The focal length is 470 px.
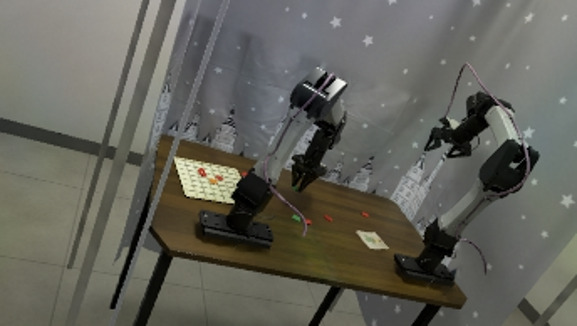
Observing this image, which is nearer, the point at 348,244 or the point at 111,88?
the point at 348,244

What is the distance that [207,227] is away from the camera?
1.159 metres

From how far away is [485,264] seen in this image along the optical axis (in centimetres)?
147.3

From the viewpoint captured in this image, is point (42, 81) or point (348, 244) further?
point (42, 81)

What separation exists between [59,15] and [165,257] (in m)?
1.746

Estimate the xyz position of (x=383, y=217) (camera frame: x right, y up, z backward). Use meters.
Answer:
(0.344, -0.201, -1.756)

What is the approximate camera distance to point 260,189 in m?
1.165

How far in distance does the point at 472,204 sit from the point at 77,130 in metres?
2.169

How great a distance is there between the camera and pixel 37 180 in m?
2.296

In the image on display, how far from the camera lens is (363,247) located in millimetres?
1484

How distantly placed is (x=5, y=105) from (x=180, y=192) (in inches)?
68.07

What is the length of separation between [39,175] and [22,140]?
1.152 feet

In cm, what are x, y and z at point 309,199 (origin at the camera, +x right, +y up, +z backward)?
(7.0, -12.5, -163.0)

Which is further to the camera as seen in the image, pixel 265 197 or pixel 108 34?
pixel 108 34

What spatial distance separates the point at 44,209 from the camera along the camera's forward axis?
7.002ft

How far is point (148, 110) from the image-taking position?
268.8 cm

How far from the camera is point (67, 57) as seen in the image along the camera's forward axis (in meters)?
2.443

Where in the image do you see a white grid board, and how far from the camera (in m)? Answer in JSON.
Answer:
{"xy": [203, 185], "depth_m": 1.397}
